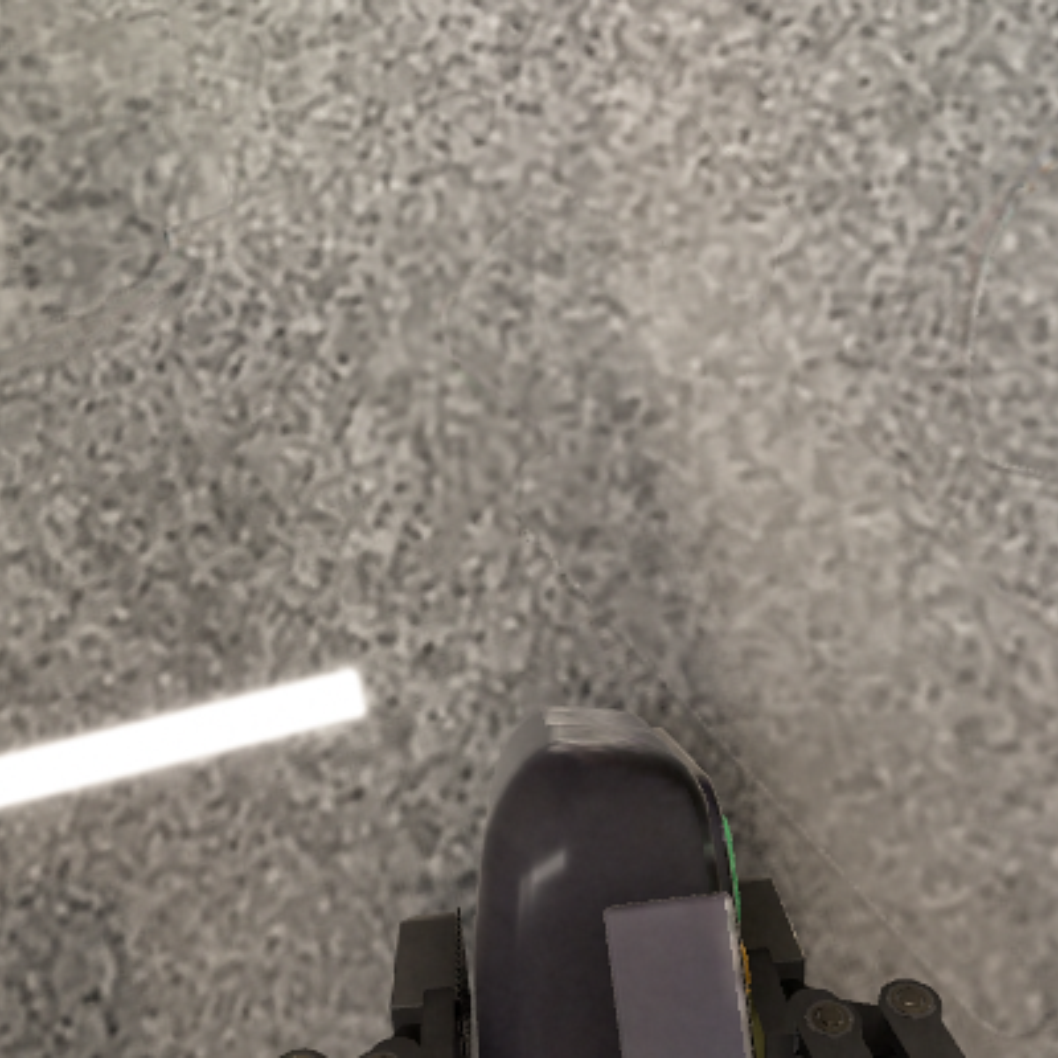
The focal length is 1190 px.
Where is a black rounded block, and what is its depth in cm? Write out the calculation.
Pixel: (628, 834)
Edges: (479, 882), (737, 882)
Size in the image = 737 - 479 = 258 px
Real size ≈ 3.1 cm
Distance from the camera = focal length × real size / size in the image = 1190 × 3.1 / 258 = 14.3 cm
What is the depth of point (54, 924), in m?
0.228
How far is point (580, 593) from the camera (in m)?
0.238
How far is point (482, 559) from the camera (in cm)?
23.9
